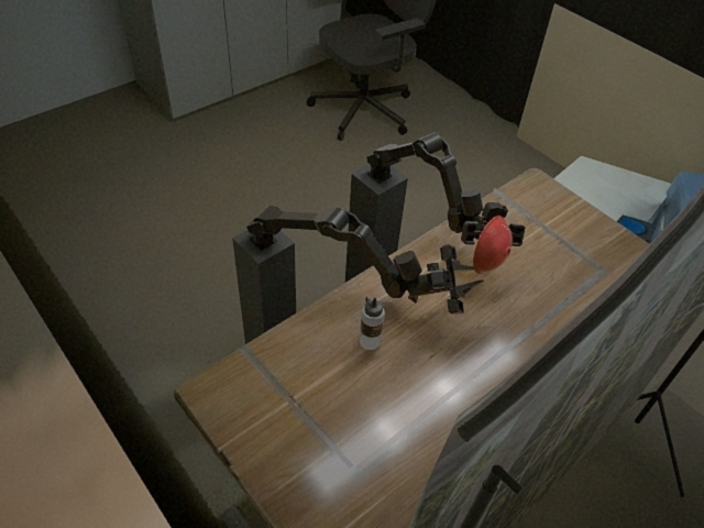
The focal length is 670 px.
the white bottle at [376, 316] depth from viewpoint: 1.76 metres
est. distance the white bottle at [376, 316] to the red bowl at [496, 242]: 0.36 metres
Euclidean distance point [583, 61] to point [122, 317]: 2.54 metres
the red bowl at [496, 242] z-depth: 1.73 metres
